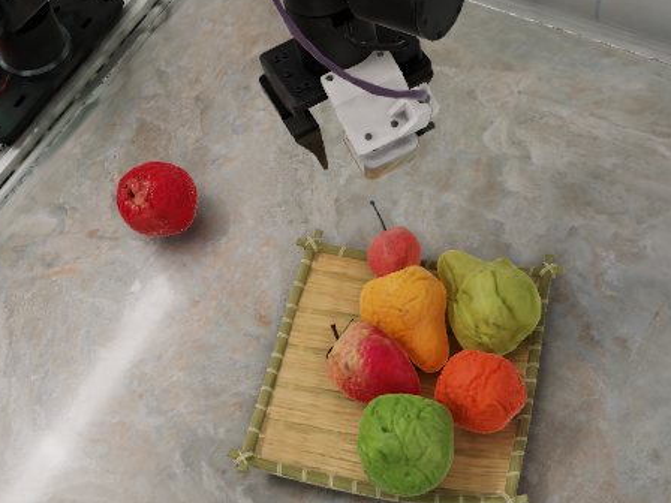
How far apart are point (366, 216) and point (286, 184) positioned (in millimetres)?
81

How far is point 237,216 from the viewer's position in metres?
0.984

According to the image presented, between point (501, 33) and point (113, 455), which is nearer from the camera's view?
point (113, 455)

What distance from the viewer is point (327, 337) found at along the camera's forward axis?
89.7cm

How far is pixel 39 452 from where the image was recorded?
0.876 meters

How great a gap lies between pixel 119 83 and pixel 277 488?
1.525 feet

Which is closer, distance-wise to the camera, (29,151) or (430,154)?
(430,154)

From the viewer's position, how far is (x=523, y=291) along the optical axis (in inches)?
32.88

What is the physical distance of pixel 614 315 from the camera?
892 mm

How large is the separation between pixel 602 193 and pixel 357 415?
0.295 meters

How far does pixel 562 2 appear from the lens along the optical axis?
1.138 meters

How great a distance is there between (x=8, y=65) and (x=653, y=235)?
24.37 inches

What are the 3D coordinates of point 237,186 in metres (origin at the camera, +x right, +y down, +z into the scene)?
(-0.088, -0.058, 1.003)

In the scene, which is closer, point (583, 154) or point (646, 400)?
point (646, 400)

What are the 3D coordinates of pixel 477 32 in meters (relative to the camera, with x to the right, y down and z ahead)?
(0.137, -0.212, 1.078)

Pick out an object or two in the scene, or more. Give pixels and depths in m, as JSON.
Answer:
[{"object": "green fruit", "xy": [400, 440], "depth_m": 0.765}, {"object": "small pinkish-red fruit", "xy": [384, 250], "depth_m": 0.885}, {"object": "yellow-green pear", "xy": [490, 301], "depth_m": 0.827}, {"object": "red-orange fruit", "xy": [462, 388], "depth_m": 0.798}, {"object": "orange fruit", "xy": [397, 297], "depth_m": 0.843}, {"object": "dark red fruit", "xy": [159, 190], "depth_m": 0.927}]

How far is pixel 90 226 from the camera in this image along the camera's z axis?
0.994 m

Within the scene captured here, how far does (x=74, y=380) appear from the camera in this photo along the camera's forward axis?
0.909 metres
